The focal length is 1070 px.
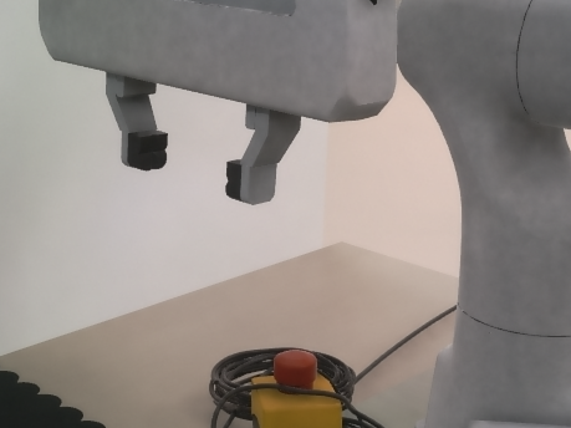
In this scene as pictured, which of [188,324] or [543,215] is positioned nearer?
[543,215]

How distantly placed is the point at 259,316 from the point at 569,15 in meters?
0.720

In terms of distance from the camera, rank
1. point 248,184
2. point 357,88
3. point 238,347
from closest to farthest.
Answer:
point 357,88, point 248,184, point 238,347

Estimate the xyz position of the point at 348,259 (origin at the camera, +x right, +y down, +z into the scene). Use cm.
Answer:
(9.1, 6.5, 153.1)

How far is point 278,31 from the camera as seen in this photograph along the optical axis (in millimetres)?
430

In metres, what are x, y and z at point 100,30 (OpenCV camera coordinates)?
(-0.088, -0.087, 0.506)

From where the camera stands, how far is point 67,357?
1185 mm

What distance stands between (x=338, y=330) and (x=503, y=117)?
0.596m

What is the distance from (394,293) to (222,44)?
989 millimetres

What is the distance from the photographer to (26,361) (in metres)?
1.172

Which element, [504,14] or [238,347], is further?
[238,347]

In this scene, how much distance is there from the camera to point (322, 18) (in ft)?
1.357

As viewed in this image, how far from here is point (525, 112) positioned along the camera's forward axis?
726mm

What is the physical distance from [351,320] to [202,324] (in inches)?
7.26

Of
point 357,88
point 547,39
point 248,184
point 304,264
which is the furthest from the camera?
point 304,264

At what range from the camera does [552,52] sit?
68.1 cm

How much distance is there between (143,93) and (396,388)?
0.659 metres

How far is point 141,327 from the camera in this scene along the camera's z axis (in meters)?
1.272

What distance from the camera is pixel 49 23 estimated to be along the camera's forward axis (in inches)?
20.85

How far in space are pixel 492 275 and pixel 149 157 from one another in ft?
1.040

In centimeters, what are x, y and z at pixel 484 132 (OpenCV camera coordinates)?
(13.6, -5.6, 73.6)

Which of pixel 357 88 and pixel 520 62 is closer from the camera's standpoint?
pixel 357 88

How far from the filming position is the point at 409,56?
76.8 centimetres
